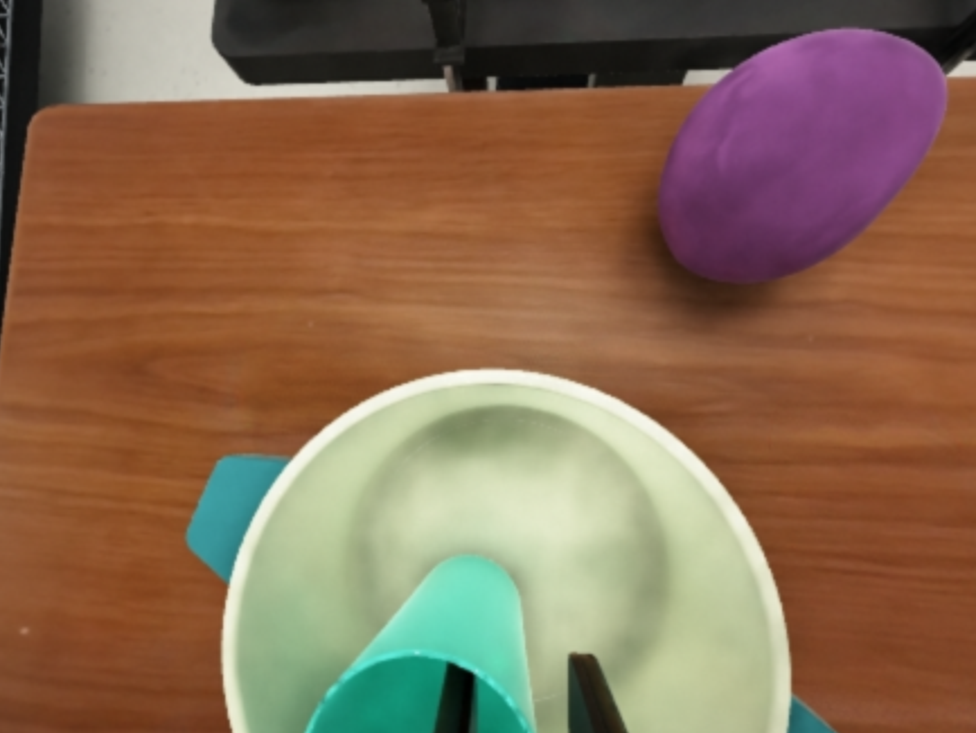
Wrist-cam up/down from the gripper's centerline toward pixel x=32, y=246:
up
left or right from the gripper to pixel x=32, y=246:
left
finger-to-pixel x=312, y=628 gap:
6.6 cm
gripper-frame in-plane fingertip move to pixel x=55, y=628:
left: 19.8 cm, then down: 2.1 cm
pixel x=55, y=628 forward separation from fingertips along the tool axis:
6.2 cm
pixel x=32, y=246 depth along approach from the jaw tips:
6.6 cm
